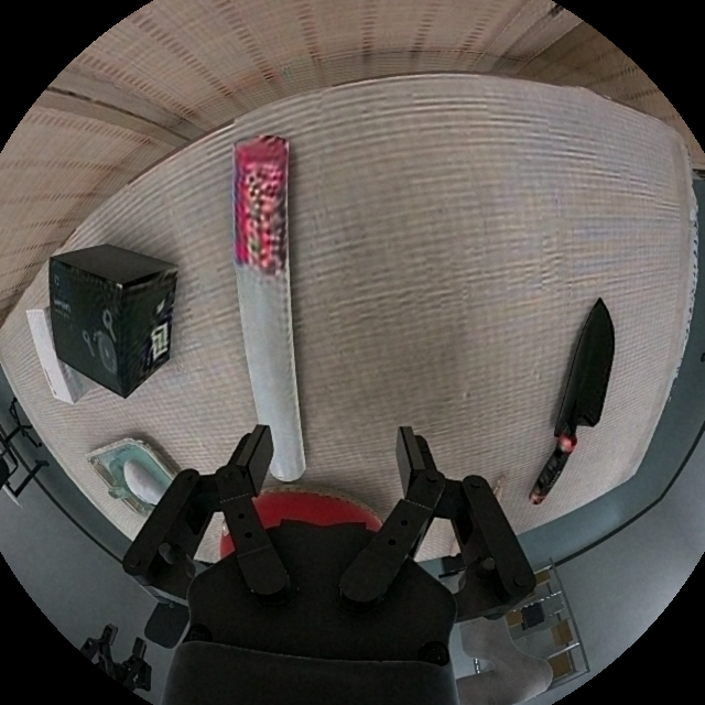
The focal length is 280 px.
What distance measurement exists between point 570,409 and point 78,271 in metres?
0.52

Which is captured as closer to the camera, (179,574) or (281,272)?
(179,574)

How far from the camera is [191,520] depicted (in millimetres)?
96

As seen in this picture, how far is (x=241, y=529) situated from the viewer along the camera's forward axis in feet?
0.24

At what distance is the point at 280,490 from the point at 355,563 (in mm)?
282

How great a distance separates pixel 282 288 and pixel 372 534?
16.5 cm

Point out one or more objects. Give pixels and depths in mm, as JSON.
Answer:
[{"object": "black box", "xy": [125, 289], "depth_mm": 145}, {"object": "white computer mouse", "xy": [149, 484], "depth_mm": 319}]

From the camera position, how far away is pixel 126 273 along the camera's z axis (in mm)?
156

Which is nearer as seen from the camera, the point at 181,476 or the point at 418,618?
the point at 418,618

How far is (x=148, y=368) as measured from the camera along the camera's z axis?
0.21 meters

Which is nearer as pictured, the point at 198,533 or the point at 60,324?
the point at 198,533

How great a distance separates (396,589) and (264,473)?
0.310 ft

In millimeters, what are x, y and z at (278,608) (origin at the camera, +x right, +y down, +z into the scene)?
(-21, 72, 53)

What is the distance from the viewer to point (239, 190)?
6.05 inches

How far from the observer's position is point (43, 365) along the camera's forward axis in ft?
0.62

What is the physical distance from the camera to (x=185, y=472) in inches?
3.94

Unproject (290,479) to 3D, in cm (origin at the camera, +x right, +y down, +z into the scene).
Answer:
(-6.5, 13.4, 26.8)

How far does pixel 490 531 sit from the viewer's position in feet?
0.25
